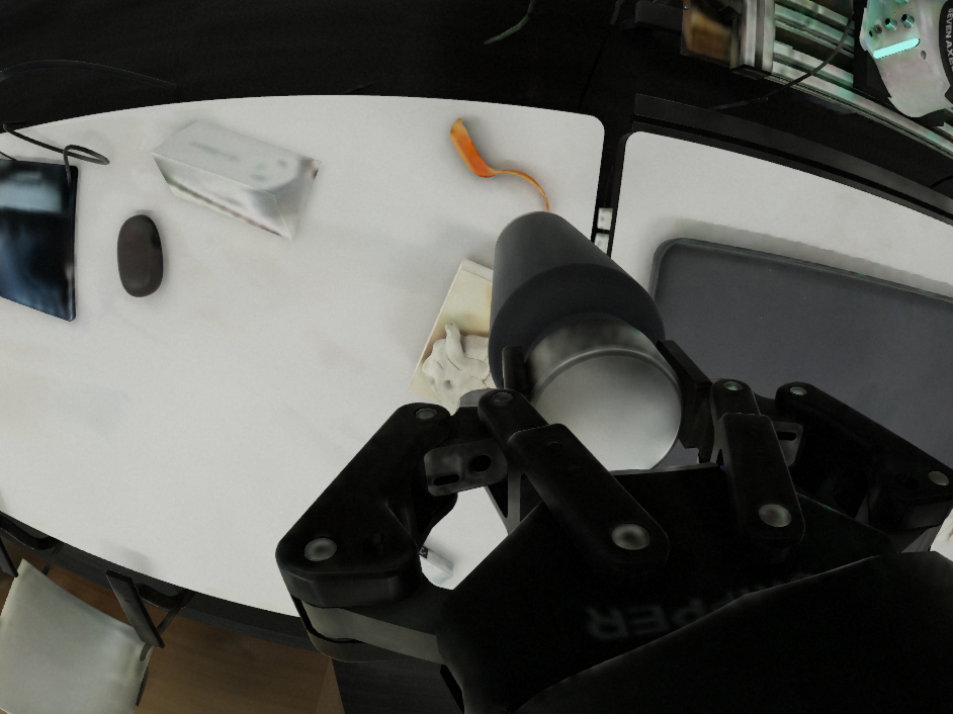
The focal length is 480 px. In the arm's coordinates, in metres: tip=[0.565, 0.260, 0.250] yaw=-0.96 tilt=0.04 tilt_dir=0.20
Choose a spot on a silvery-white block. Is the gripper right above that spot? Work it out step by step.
Silvery-white block: pixel (267, 200)
Where the gripper would land: (528, 259)
Error right in the image: about -0.248 m
Error up in the image: about 0.059 m
Image right, in the arm's axes = (cos(yaw), sin(yaw)) = (cos(-0.96), sin(-0.96)) = (0.574, -0.819)
Image up, in the arm's axes = (-sin(yaw), cos(yaw)) = (0.819, 0.574)
Move = error right * image right + error up * image up = -0.248 * (0.574, -0.819) + 0.059 * (0.819, 0.574) = (-0.094, 0.237) m
Target = tip + move = (0.565, 0.260) + (-0.094, 0.237) = (0.471, 0.497) m
Length of the move = sqrt((-0.094)^2 + 0.237^2) = 0.255 m
Lined up (within 0.02 m)? 0.255 >= 0.02, so no
